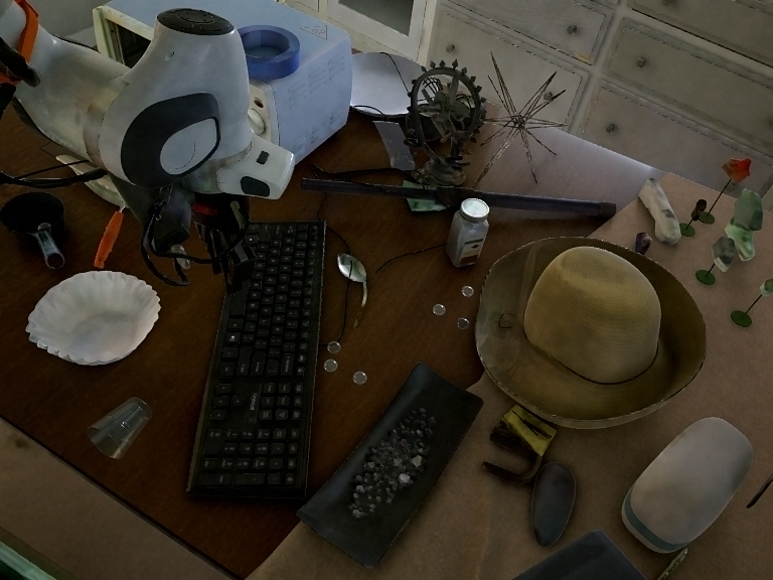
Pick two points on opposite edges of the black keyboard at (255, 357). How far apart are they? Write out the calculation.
Real span ≈ 14.0 cm
Edge pixels: (212, 354), (315, 363)
Apparent span = sqrt((315 - 212)^2 + (363 - 354)^2) = 103 px
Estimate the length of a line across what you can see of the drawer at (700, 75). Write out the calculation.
Real span ≈ 19.1 cm
Edge pixels: (685, 110), (711, 54)
Apparent span = sqrt((711 - 685)^2 + (110 - 54)^2) = 62 px
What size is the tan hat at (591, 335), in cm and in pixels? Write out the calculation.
Real span ≈ 31.0 cm
Edge pixels: (480, 298), (699, 371)
Apparent span = sqrt((699 - 480)^2 + (371 - 298)^2) = 231 px
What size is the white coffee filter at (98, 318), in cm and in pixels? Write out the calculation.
Real span ≈ 13.8 cm
Edge pixels: (52, 287), (138, 345)
Apparent span = sqrt((138 - 52)^2 + (345 - 287)^2) = 104 px
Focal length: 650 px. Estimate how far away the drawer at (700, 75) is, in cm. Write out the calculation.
Distance = focal length * real span / apparent span = 650 * 19.1 / 62 = 200.2 cm
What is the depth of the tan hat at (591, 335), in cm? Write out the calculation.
Distance = focal length * real span / apparent span = 650 * 31.0 / 231 = 87.2 cm
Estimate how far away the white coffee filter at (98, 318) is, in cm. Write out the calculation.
Distance = focal length * real span / apparent span = 650 * 13.8 / 104 = 86.2 cm
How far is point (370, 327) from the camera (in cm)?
93.1
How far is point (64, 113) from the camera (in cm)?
57.3
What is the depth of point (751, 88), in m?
1.951
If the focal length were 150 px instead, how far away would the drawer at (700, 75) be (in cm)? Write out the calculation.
Distance = focal length * real span / apparent span = 150 * 19.1 / 62 = 46.2 cm
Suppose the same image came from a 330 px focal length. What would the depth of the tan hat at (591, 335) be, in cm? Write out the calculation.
Distance = focal length * real span / apparent span = 330 * 31.0 / 231 = 44.3 cm
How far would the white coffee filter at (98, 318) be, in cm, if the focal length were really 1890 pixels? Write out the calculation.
Distance = focal length * real span / apparent span = 1890 * 13.8 / 104 = 250.8 cm
